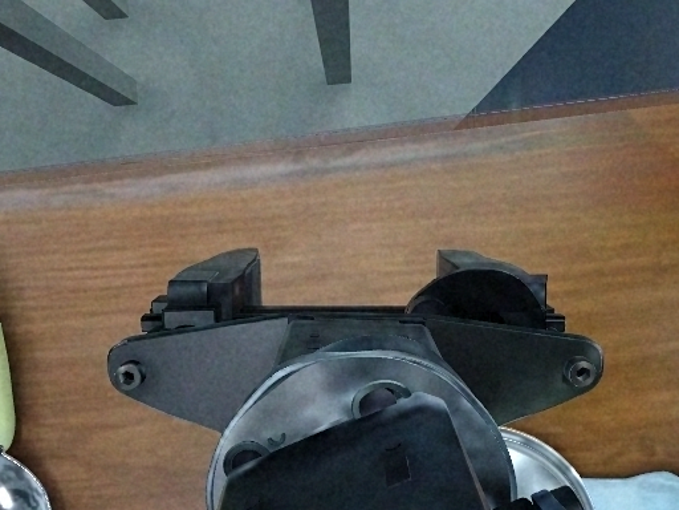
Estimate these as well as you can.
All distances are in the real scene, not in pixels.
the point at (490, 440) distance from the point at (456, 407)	7 millimeters.
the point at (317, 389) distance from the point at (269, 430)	9 millimeters.
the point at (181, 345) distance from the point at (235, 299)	22 millimeters.
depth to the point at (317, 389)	73 millimeters.
